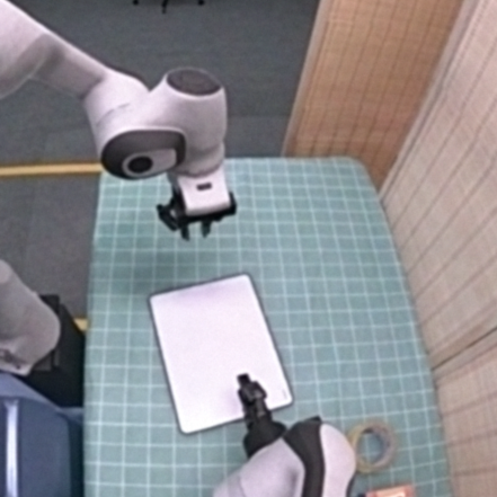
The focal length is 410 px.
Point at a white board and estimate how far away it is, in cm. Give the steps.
Pixel: (206, 363)
Opposite edges: (202, 282), (238, 421)
Apparent span = √((238 − 202)² + (421 − 282)²) = 144 px
Physical span ≈ 30.0 cm
Depth = focal length × physical span / apparent span = 410 × 30.0 / 144 = 85.4 cm
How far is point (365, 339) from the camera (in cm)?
82.4
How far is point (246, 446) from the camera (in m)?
0.579
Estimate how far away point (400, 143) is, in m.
1.361
